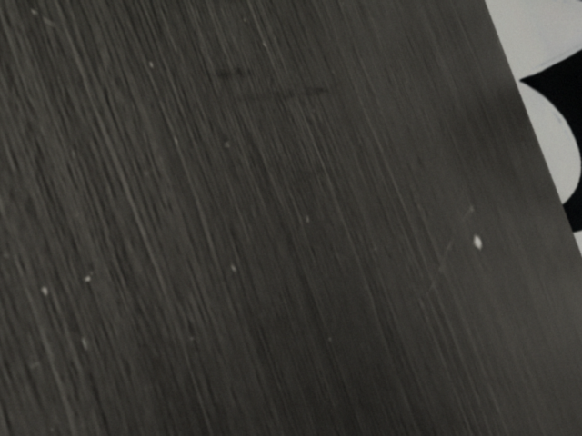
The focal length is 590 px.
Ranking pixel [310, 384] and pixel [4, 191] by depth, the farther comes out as pixel [310, 384].
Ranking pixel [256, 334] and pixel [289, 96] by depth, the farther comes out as pixel [289, 96].
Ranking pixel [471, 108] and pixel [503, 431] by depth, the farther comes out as pixel [471, 108].
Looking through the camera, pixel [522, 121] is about 406 mm away.
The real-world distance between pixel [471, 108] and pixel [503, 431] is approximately 192 mm.
